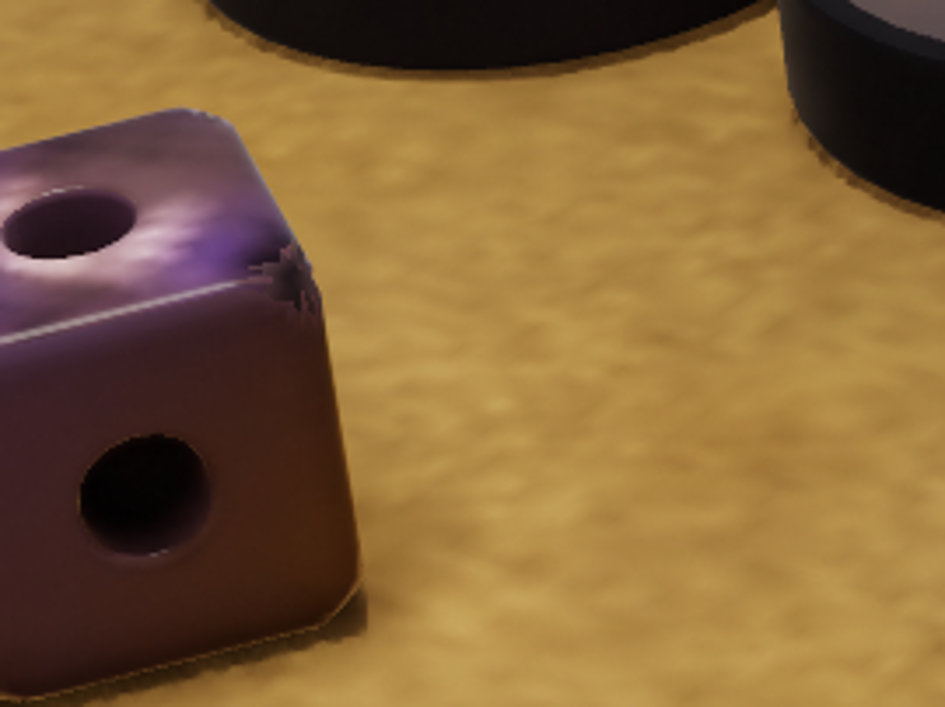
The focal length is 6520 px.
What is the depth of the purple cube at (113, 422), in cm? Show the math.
True span ≈ 4.7 cm
Edge pixels: (44, 140), (173, 664)
Span in the image = sqrt((173 - 44)^2 + (664 - 140)^2) = 540 px
Depth = focal length * true span / span in the image = 6520 * 4.7 / 540 = 56.7 cm
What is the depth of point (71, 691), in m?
0.550
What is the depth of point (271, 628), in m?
0.549
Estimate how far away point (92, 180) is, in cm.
55.3
